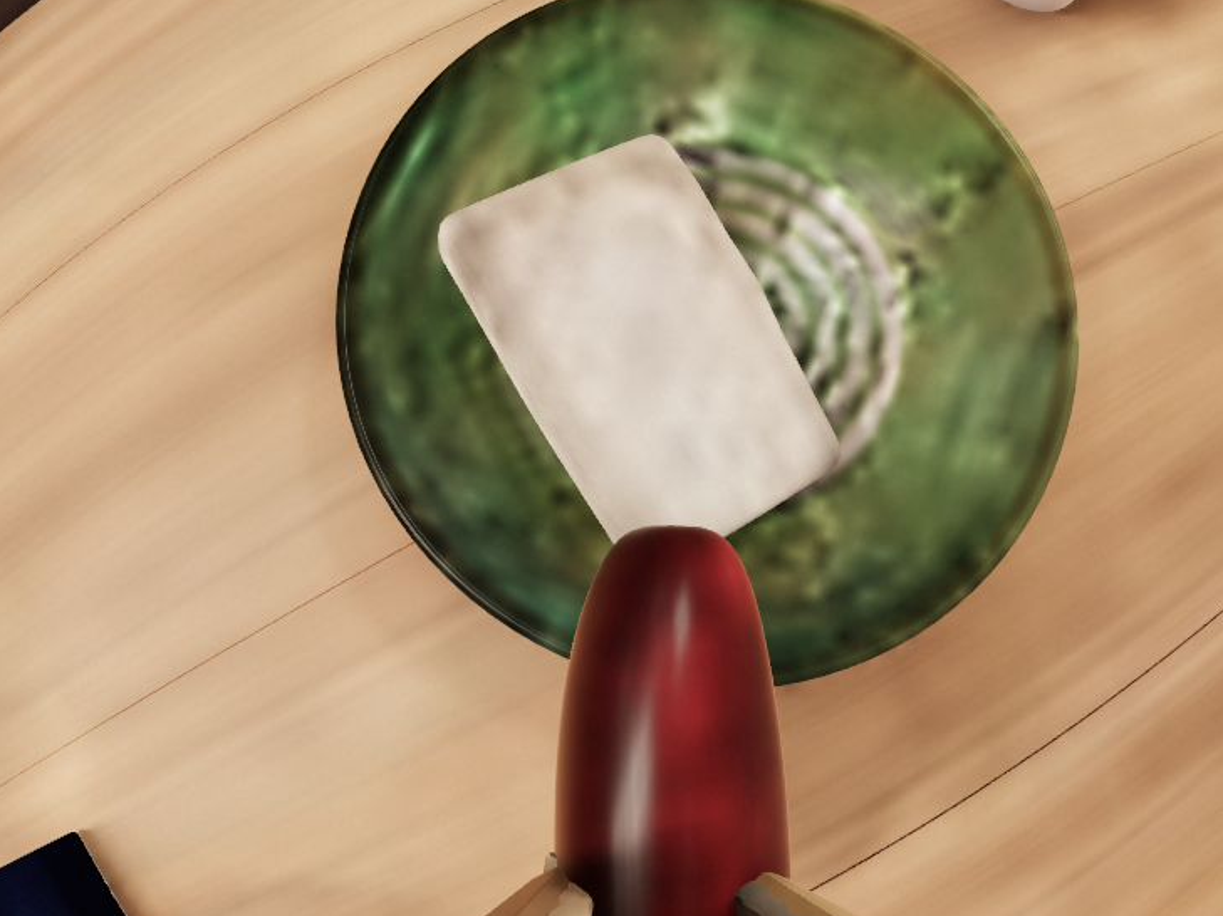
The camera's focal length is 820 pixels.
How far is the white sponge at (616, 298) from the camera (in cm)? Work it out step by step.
True size: about 10.6 cm
Edge pixels: (545, 174), (746, 524)
Apparent size = sqrt((746 - 545)^2 + (524 - 174)^2) = 404 px
Depth = focal length * true size / apparent size = 820 * 10.6 / 404 = 21.5 cm
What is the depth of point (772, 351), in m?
0.212
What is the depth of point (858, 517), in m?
0.233
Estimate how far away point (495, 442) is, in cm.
22.5
